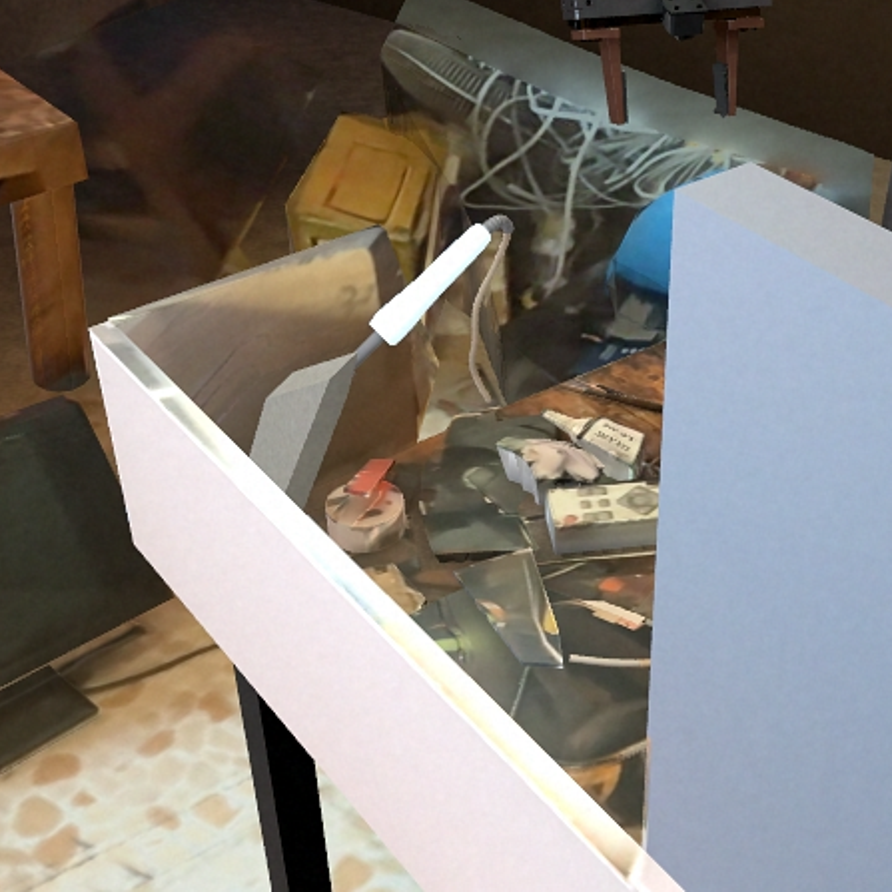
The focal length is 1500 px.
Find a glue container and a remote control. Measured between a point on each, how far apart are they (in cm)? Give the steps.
Glue container: pixel (605, 438), depth ≈ 105.5 cm
Remote control: pixel (637, 507), depth ≈ 98.9 cm
Difference in the image plane ≈ 4.9 cm
Depth difference = 105.5 − 98.9 = 6.6 cm
Total distance = √(difference in the image plane² + depth difference²) = √(4.9² + 6.6²) = 8.2 cm
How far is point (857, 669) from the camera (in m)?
0.436
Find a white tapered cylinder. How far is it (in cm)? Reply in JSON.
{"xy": [388, 326], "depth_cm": 92.5}
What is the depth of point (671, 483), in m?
0.480
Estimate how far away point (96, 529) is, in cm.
176.5
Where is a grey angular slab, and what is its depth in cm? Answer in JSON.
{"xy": [300, 406], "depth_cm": 93.4}
